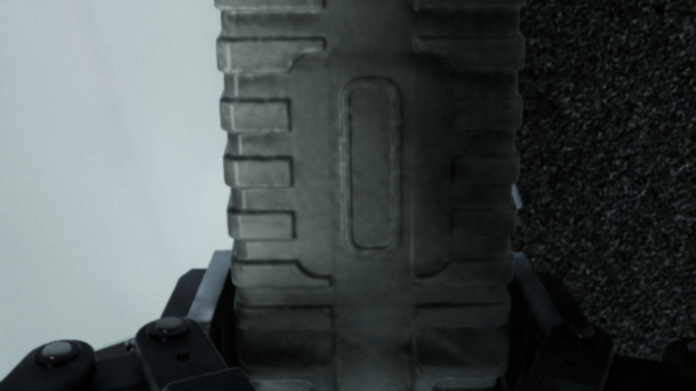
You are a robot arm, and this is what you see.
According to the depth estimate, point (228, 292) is 16.8 centimetres from the camera.
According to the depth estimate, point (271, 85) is 14.3 centimetres from the camera.
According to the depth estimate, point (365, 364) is 16.9 centimetres from the camera.
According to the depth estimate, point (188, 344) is 14.5 centimetres from the camera.
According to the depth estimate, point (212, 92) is 25.3 centimetres from the camera.
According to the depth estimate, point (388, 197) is 14.9 centimetres from the camera.
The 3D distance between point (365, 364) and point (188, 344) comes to 4.1 centimetres.
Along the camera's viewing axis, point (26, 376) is 13.7 centimetres out.
